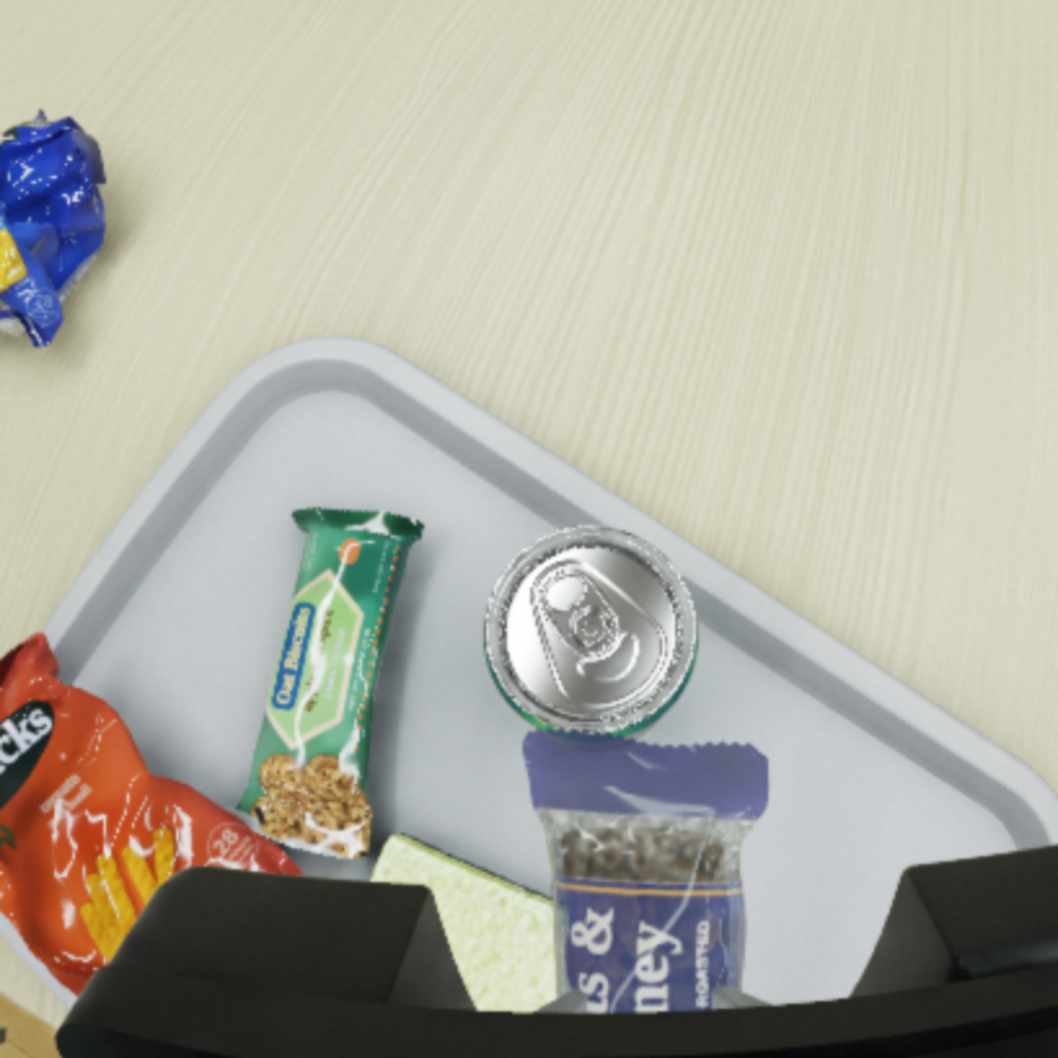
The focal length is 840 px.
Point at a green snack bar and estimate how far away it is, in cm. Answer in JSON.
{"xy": [288, 779], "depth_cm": 27.5}
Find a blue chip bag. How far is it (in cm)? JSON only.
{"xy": [21, 241], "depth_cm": 31.6}
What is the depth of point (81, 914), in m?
0.224
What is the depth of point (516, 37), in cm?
42.1
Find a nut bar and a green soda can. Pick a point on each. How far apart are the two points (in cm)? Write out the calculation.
Nut bar: pixel (655, 836), depth ≈ 14.5 cm
Green soda can: pixel (635, 629), depth ≈ 21.4 cm
Gap in the image plane ≈ 3.0 cm
Depth gap = 21.4 - 14.5 = 6.9 cm
Distance = sqrt(gap in the image plane^2 + depth gap^2) = sqrt(3.0^2 + 6.9^2) = 7.5 cm
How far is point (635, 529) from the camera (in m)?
0.314
